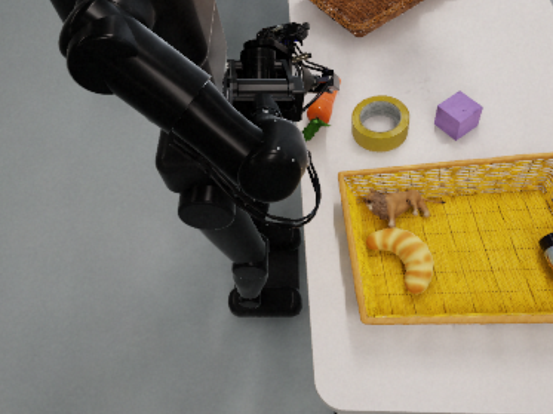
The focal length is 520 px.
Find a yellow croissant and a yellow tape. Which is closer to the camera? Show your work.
Yellow croissant: pixel (420, 260), depth ≈ 85.9 cm
Yellow tape: pixel (396, 107), depth ≈ 104.2 cm
Depths: 85.9 < 104.2
Closer to the camera: yellow croissant
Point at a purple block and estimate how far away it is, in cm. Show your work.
Position in the image: (460, 107)
Edges: (441, 102), (474, 127)
Apparent size = √((474 - 441)² + (127 - 102)²) = 41 px
True size ≈ 8.2 cm
Depth = focal length × true size / apparent size = 520 × 8.2 / 41 = 104.0 cm
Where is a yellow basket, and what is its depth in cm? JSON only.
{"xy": [472, 264], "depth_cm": 87.8}
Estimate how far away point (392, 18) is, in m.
1.24
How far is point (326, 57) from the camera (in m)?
1.22
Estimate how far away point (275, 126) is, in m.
0.65
